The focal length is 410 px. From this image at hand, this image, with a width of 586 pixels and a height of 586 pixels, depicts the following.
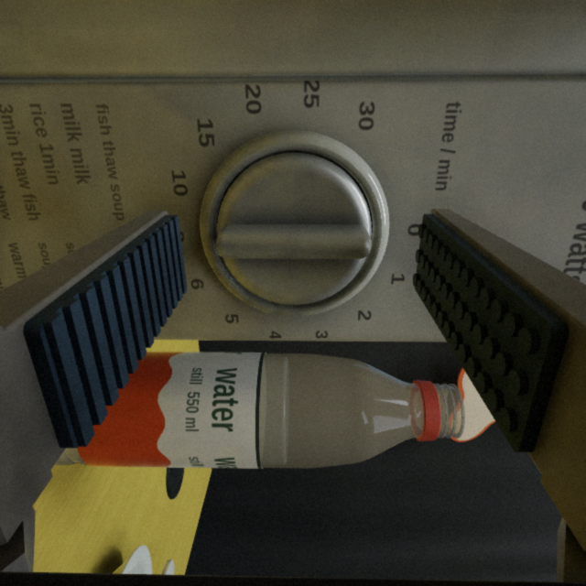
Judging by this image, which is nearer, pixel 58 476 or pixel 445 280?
pixel 445 280

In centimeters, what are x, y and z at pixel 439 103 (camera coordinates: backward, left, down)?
(-10.5, -3.7, -4.8)

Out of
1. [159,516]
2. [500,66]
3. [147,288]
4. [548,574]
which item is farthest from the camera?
[548,574]

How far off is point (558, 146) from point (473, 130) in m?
0.023

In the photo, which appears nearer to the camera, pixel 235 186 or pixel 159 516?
pixel 235 186

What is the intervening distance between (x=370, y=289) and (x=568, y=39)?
0.256ft

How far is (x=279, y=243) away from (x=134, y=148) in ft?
0.157

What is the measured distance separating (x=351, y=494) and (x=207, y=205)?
0.845 m

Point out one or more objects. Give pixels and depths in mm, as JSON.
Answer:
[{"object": "clear bottle", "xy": [273, 391], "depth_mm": 194}, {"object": "black disc", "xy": [172, 476], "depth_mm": 433}]

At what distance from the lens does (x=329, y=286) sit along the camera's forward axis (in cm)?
11.8

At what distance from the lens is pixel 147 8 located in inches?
3.86

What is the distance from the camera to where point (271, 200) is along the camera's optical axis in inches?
4.29

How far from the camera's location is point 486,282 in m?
0.062

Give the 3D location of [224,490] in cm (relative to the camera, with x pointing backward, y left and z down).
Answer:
(-82.8, 13.7, 39.6)

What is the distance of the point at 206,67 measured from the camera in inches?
4.05

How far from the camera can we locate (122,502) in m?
0.316

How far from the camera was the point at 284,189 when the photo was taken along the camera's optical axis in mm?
108

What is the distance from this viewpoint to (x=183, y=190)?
4.54 inches
